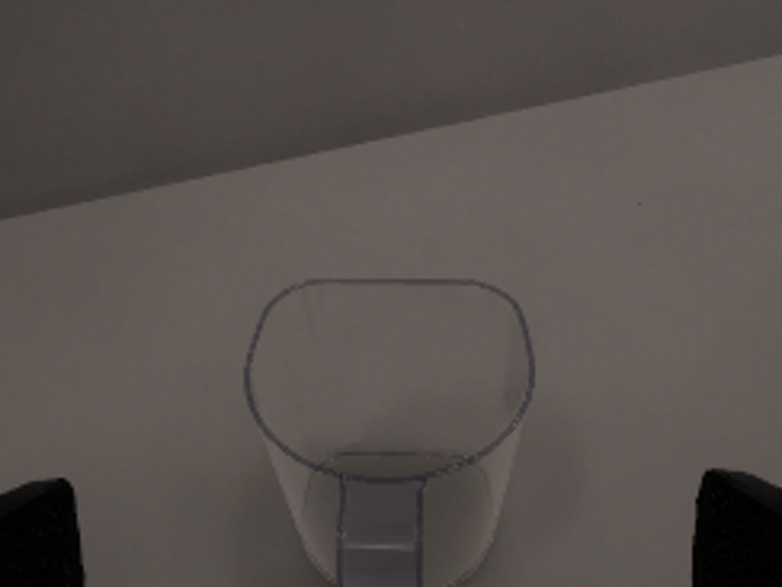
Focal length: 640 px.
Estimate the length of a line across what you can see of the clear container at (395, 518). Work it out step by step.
Actual size ≈ 5.7 cm
Edge pixels: (269, 455), (515, 455)
Size in the image = 515 − 269 = 246 px
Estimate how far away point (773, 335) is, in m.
0.265
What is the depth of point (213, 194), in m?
0.347
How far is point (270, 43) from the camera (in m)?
0.331
